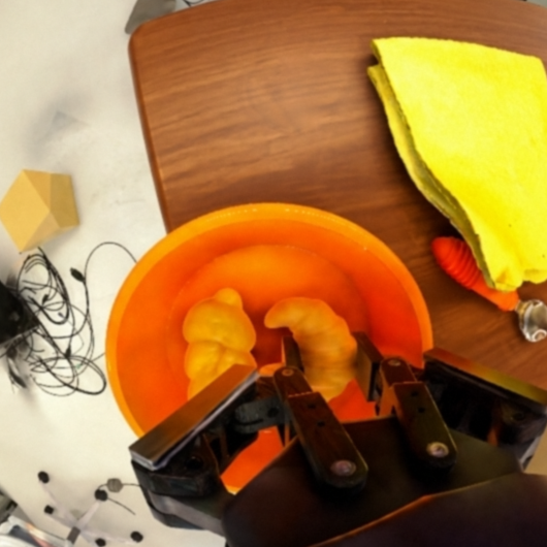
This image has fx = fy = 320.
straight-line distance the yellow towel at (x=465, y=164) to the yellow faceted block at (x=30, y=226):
1002 millimeters
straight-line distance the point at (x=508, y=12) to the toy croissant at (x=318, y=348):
291 millimeters
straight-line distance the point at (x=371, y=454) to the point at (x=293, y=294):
107 millimeters
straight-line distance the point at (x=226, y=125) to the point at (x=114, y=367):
138 millimeters
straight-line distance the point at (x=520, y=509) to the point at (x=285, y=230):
137 millimeters
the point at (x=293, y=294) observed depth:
174 millimeters
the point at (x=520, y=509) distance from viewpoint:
26 millimeters
